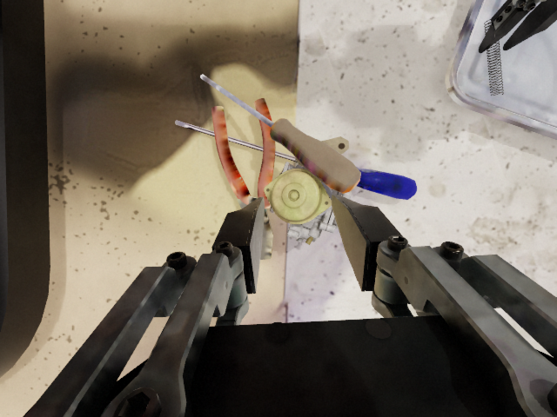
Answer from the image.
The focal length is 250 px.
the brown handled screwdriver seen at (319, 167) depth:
212 mm
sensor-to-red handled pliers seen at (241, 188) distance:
291 mm
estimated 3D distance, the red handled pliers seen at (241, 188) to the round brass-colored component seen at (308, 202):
101 mm
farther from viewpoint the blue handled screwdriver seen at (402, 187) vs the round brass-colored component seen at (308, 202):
the blue handled screwdriver
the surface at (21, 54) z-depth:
241 mm
